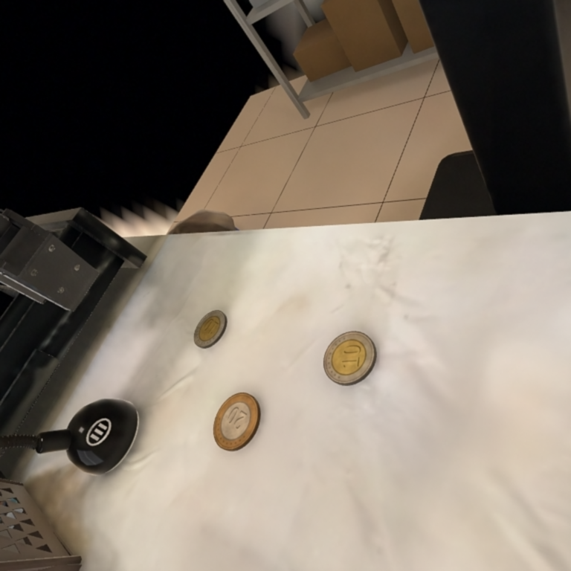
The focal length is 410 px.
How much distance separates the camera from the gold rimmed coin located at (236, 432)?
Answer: From the lens, the gold rimmed coin located at (236, 432) is about 0.208 m away.
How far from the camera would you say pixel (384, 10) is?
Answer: From where the picture was taken, pixel (384, 10) is about 1.596 m away.
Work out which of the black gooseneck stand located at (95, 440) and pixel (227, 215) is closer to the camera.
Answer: Of the black gooseneck stand located at (95, 440) and pixel (227, 215), nearest the camera position is the black gooseneck stand located at (95, 440).
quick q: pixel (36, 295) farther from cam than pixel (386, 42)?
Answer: No
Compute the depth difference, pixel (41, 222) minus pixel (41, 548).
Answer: Along the viewing axis, pixel (41, 222) lies beyond pixel (41, 548) by 0.121 m.
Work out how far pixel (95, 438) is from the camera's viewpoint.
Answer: The distance between the lens and pixel (95, 438) is 0.233 m.
